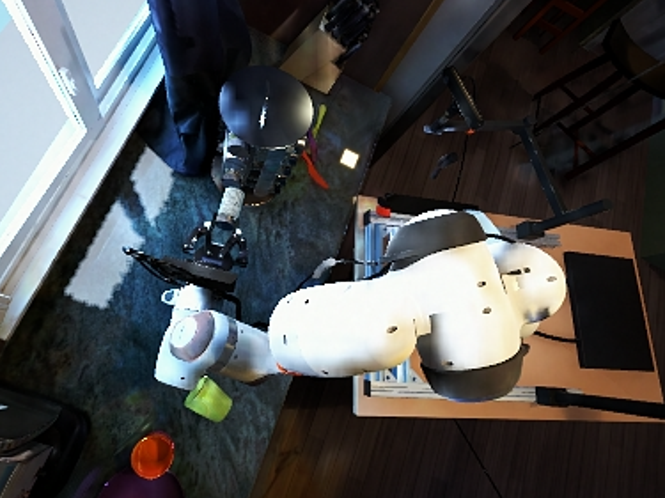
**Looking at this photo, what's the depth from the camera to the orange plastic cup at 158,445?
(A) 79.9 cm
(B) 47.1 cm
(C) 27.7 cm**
(A)

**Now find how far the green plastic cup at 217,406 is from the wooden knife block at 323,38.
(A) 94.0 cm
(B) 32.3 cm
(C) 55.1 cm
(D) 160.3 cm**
(A)

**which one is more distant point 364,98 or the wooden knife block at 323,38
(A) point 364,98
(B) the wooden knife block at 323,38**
(A)

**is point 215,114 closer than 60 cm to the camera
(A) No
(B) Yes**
(A)

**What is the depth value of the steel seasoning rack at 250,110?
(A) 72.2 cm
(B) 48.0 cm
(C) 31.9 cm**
(A)

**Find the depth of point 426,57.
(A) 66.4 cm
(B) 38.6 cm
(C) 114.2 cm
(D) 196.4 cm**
(C)

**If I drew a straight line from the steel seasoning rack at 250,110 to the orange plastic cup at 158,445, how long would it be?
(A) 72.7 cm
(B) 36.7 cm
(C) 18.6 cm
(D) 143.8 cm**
(A)

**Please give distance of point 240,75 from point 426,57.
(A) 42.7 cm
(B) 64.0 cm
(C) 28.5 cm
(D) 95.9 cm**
(B)

